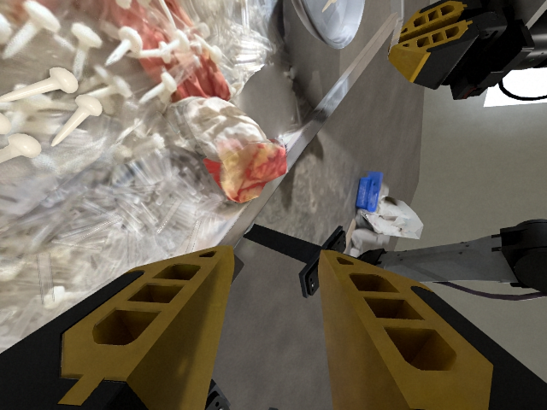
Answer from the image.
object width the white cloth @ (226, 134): 6.9 centimeters
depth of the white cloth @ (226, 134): 25.8 centimeters
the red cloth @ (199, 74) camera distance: 23.5 centimeters
